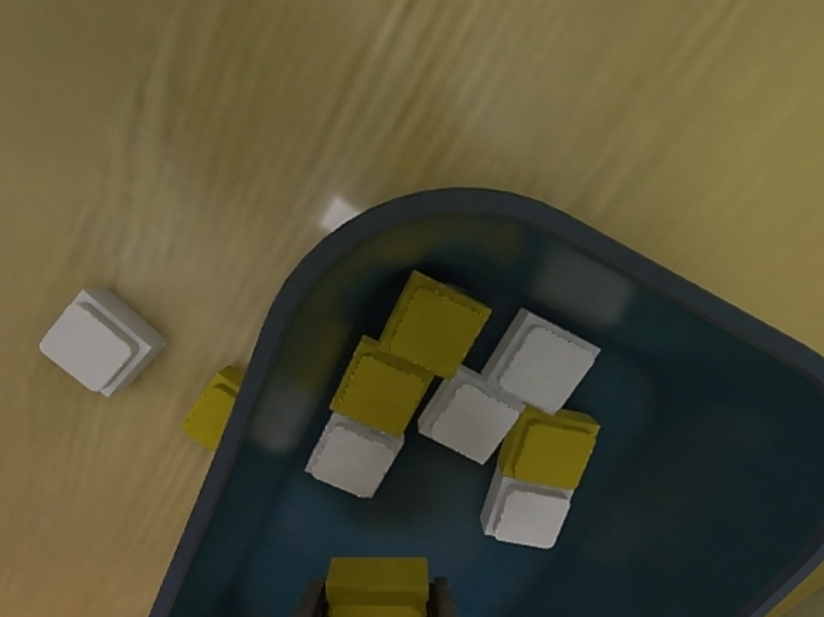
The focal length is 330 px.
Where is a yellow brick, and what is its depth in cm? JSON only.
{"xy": [397, 391], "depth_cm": 12.3}
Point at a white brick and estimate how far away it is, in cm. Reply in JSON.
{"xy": [343, 442], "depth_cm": 12.9}
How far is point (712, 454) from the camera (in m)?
0.114
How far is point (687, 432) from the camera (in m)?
0.122
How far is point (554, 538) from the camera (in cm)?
14.1
